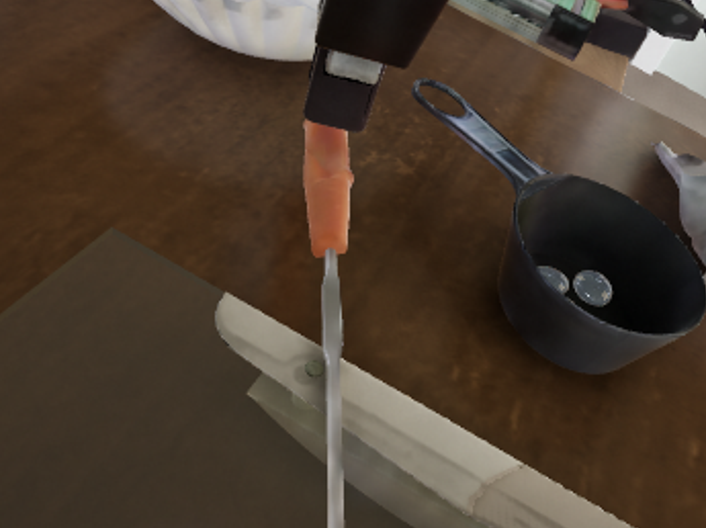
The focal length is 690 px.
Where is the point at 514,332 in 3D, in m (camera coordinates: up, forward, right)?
(-0.029, 0.294, 0.070)

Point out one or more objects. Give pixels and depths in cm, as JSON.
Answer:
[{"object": "black small pan", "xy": [600, 240], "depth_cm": 31.9}]

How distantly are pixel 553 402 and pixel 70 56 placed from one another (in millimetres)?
268

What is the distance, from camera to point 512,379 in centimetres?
27.7

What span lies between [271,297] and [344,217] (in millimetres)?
48

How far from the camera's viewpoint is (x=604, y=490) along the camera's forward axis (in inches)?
10.03

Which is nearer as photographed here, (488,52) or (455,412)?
(455,412)

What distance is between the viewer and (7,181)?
27.9 cm

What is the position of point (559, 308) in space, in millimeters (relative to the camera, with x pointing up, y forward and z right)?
(-17, 257, 79)

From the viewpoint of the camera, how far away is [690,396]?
29.6cm

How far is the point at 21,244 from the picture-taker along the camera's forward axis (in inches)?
10.34

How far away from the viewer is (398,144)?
1.179 ft

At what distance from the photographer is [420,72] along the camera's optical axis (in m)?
0.414

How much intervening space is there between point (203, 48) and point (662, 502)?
303 millimetres

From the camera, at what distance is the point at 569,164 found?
391mm

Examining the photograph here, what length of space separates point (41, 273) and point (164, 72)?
0.133 m

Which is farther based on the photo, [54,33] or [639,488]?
[54,33]

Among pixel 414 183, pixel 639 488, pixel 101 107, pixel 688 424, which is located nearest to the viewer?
pixel 639 488
